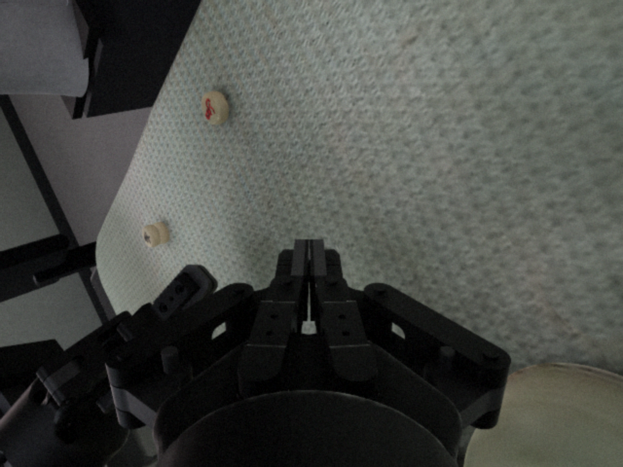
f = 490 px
[request] Which one is closer to the lens, the spot at pixel 447,385 or the spot at pixel 514,421, in this image?
[reply] spot at pixel 447,385
[request] distance from camera to the spot at pixel 66,101? In inches, please. Leave out the unit.
[reply] 24.6
[request] What's the camera's distance to the spot at pixel 290,458? In inches, please. Leave out the unit.
[reply] 3.3
